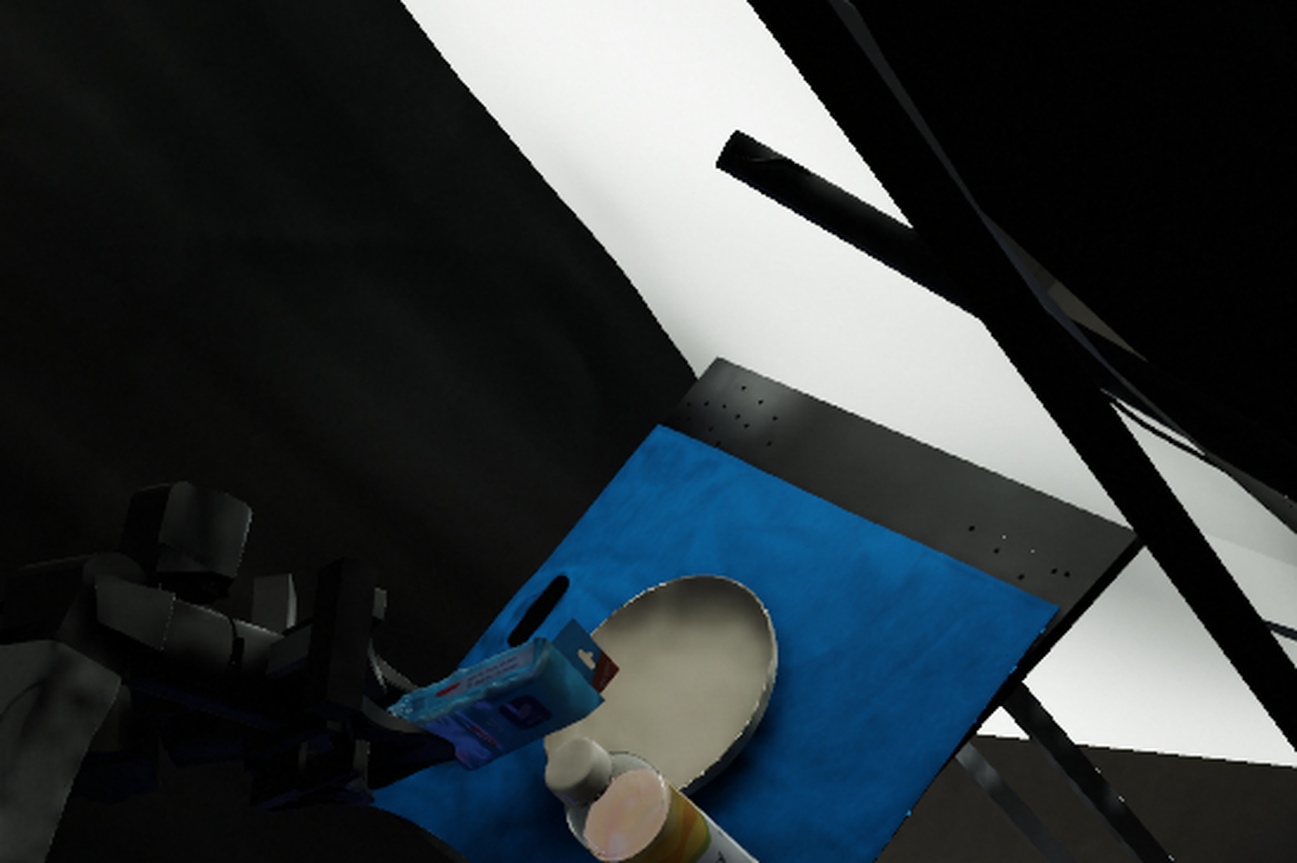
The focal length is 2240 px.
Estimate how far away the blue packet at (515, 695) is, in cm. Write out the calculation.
Actual span ≈ 13.6 cm
Edges: (434, 734), (606, 654)
Span in pixels = sqrt((606 - 434)^2 + (734 - 654)^2) = 190 px
Depth = focal length * actual span / span in pixels = 2240 * 13.6 / 190 = 160.3 cm
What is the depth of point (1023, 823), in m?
2.052
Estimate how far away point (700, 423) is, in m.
1.855
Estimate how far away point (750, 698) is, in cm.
160.9
